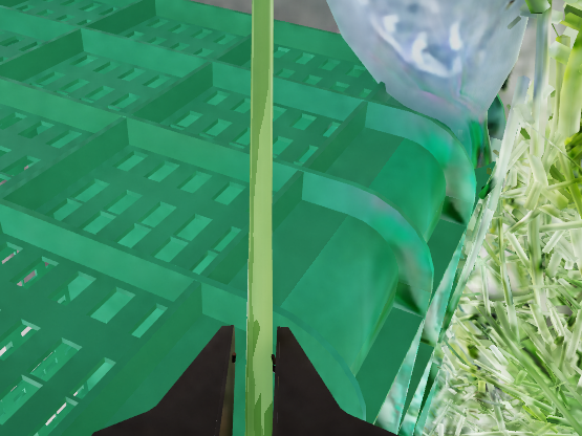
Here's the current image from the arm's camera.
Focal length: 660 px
**Question:** What is the true 3D distance from the long green leaf located at x=264, y=326 to point x=287, y=136? Answer in m.
**Answer:** 0.262m.

**Question:** Which object, point x=136, y=12 or point x=430, y=278, has more distance to the camera?
**Answer:** Point x=136, y=12.

**Question:** distance from camera to point x=268, y=218? Answer in m.
**Answer:** 0.096m.

**Question:** Point x=482, y=22 is how far from the camera? Answer in m.
**Answer:** 0.324m.

**Question:** I'd like to know the distance between point x=430, y=278 and point x=136, y=12. Answer in m.
**Answer:** 0.290m.

**Question:** Point x=391, y=350: more than 0.2m from the lens or not? Reply YES or NO.
**Answer:** YES.

**Question:** Which is nearer to the camera, would you say: point x=287, y=136 or the long green leaf located at x=264, y=326?
**Answer:** The long green leaf located at x=264, y=326.

**Question:** I want to know how far point x=562, y=191 is from the camera. Answer in m.
**Answer:** 0.352m.

